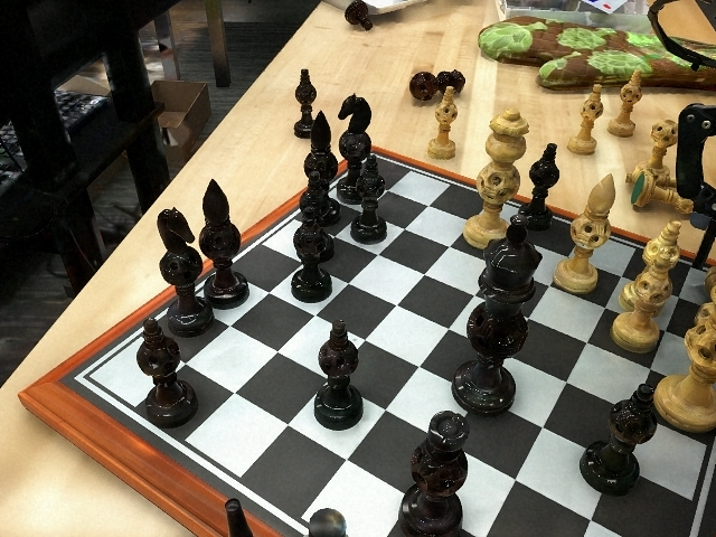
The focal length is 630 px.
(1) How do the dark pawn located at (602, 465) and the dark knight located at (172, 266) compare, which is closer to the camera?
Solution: The dark pawn.
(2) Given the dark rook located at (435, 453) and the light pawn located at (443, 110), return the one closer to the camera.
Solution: The dark rook.
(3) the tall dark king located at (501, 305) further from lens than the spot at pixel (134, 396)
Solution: No.
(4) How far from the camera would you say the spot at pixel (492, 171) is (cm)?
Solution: 44.2cm.
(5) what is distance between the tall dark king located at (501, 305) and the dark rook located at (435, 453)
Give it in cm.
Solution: 8.6cm.
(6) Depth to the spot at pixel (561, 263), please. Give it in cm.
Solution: 45.0cm.
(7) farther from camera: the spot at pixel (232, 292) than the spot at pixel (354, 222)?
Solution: No.
